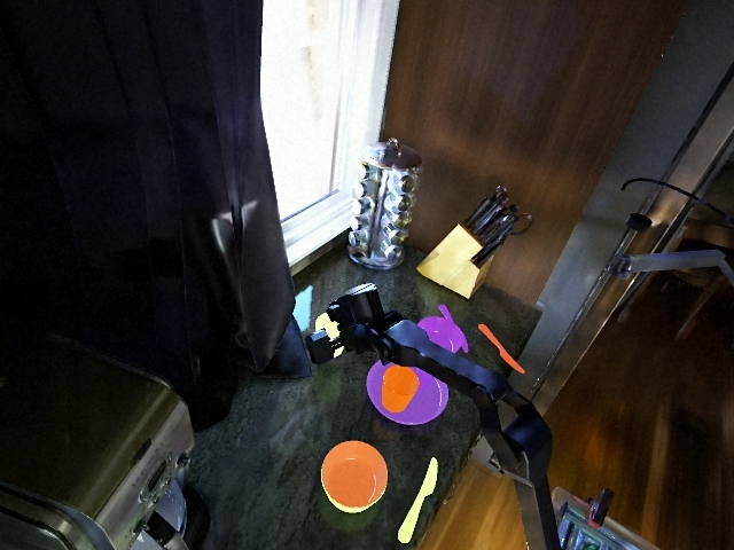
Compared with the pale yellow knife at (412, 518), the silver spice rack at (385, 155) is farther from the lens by 0.380 metres.
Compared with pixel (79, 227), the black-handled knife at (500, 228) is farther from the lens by 0.501 metres.
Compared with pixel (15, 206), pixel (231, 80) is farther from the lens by 0.166 metres.
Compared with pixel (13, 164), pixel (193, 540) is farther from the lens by 0.202 metres.
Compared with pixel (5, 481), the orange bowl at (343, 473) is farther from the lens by 0.396 metres.
